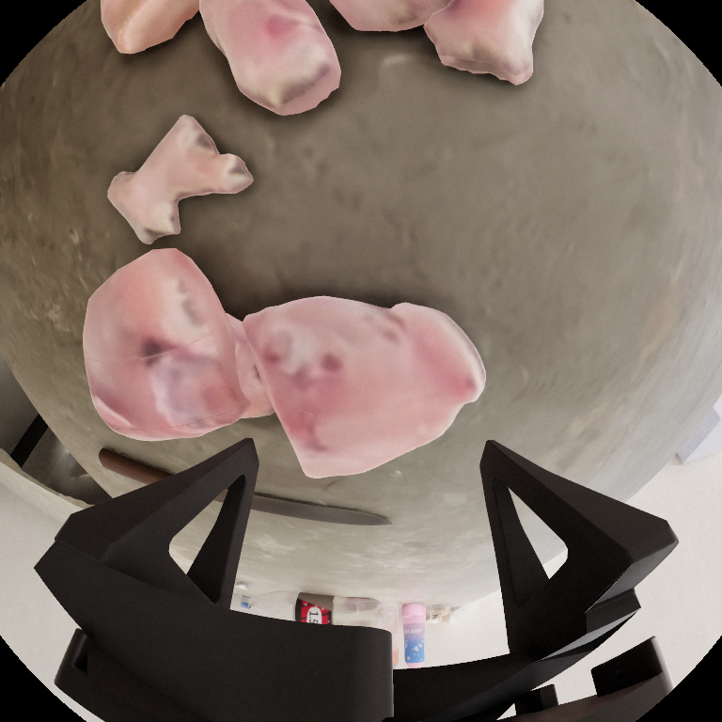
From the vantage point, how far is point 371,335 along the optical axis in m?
0.10

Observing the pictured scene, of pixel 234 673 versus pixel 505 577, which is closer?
pixel 234 673

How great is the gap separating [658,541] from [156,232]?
181mm

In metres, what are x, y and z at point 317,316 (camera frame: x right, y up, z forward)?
(-0.014, 0.015, 0.102)

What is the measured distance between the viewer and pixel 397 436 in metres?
0.10

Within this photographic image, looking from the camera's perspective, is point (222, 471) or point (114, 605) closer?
point (114, 605)

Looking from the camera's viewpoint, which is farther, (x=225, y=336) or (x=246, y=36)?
(x=225, y=336)

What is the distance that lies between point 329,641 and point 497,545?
8.3 cm

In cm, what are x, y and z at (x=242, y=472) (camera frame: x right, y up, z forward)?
(-4.2, -3.9, 9.9)

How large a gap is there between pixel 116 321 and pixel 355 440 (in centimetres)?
9.0

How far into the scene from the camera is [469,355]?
0.10 metres

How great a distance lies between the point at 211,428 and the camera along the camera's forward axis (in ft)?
0.39

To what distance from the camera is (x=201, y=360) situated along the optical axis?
0.10 m

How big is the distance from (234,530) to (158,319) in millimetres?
74

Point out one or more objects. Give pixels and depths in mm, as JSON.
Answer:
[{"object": "pale pink meat scrap", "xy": [185, 148], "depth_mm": 78}, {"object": "oval meat chunk", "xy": [268, 68], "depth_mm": 55}]

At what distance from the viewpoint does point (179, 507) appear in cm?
6.2

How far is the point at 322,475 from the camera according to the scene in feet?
0.43

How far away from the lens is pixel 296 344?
0.331 ft
